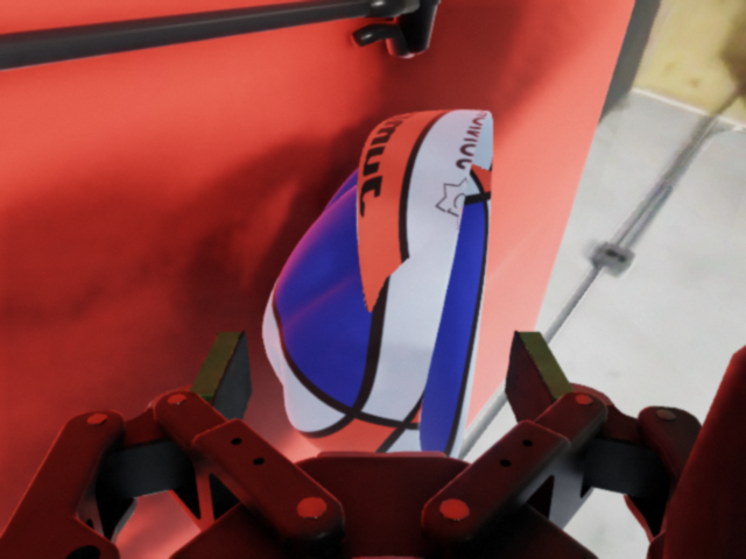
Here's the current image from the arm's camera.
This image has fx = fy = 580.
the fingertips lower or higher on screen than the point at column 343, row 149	Lower
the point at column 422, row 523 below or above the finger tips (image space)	Below
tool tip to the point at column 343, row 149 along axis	0.066 metres
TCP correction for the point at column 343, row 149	Left by 0.015 metres, up by 0.058 metres
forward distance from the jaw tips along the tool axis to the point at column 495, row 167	0.211 metres
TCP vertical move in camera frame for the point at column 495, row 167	Up
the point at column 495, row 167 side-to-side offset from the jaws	Right by 0.082 metres
